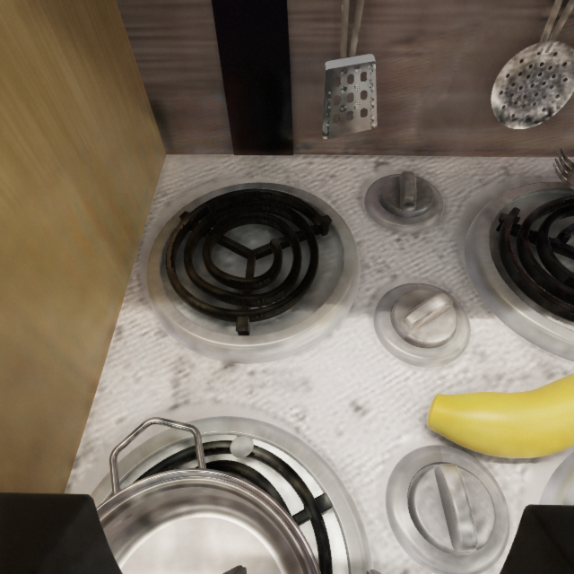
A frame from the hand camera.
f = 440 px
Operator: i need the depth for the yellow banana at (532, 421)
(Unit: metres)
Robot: 0.19 m.
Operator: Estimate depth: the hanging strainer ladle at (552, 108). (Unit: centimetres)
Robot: 26 cm.
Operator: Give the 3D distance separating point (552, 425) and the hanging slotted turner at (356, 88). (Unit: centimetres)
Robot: 20 cm.
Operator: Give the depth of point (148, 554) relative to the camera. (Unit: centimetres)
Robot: 18 cm.
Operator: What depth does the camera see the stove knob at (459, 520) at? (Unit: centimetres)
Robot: 18 cm.
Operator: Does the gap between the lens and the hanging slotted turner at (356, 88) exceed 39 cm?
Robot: Nope.
